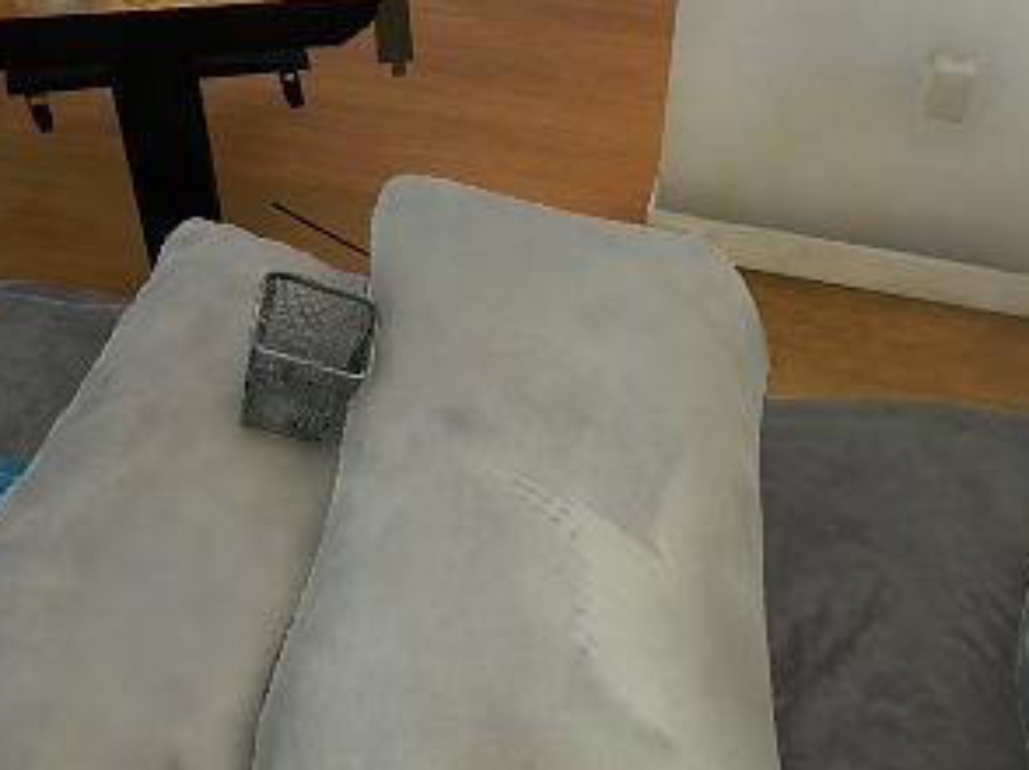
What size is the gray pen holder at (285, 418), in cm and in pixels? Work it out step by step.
Physical size ≈ 13.6 cm
Edge pixels: (288, 440), (327, 283)
Size in the image = √((327 − 288)² + (440 − 283)²) = 162 px
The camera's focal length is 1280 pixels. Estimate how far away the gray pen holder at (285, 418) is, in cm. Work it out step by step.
Distance from the camera = focal length × physical size / size in the image = 1280 × 13.6 / 162 = 107.5 cm
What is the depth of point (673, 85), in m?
2.286
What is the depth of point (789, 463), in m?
1.364
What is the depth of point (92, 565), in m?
0.964
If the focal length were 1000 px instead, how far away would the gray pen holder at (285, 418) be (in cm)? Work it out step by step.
Distance from the camera = focal length × physical size / size in the image = 1000 × 13.6 / 162 = 84.0 cm
